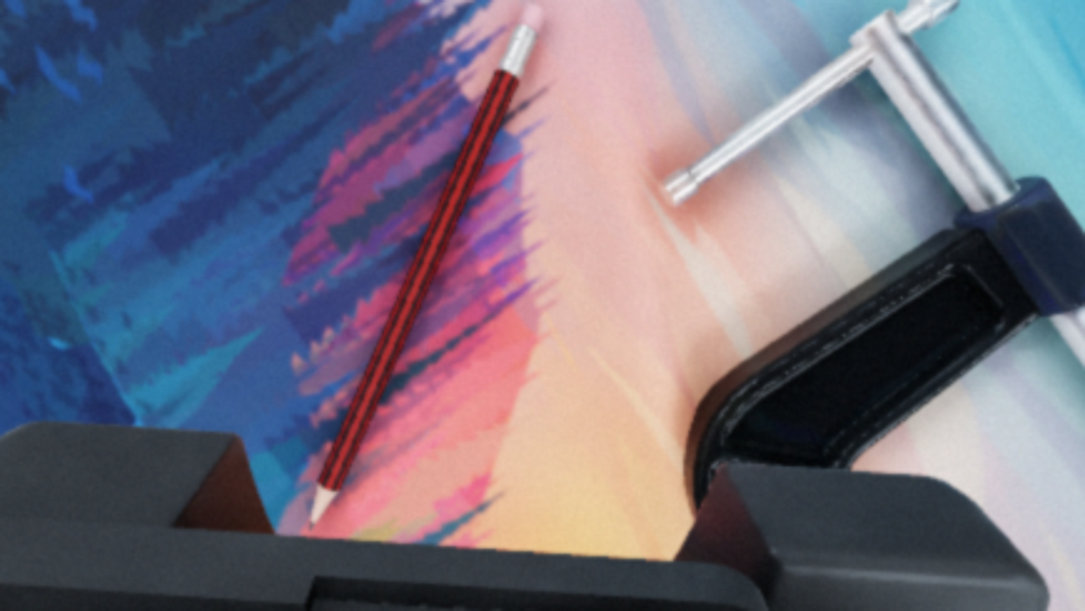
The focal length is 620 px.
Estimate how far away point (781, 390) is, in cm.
19.4
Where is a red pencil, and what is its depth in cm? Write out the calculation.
Pixel: (530, 18)
Opposite edges: (310, 531), (538, 5)
Span in the image = √((538 - 310)² + (531 - 5)²) = 573 px
True span ≈ 18.8 cm
Depth = focal length × true span / span in the image = 620 × 18.8 / 573 = 20.3 cm
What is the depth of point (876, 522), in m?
0.045
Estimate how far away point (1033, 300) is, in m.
0.183
